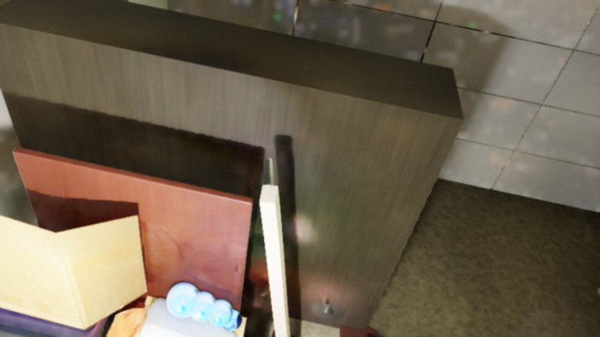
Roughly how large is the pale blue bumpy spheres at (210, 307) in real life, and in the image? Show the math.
True span ≈ 36.5 cm
Endpoints: (167, 296), (241, 315)
Span in pixels = √((241 - 167)² + (315 - 296)²) = 76 px
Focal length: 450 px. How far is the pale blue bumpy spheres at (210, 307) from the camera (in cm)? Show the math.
Distance from the camera = focal length × true span / span in pixels = 450 × 36.5 / 76 = 216.1 cm
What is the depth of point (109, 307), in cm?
188.8
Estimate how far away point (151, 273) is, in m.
2.12
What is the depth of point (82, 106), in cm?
229.7
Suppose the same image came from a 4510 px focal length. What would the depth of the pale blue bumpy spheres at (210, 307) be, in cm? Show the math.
Distance from the camera = focal length × true span / span in pixels = 4510 × 36.5 / 76 = 2166.0 cm
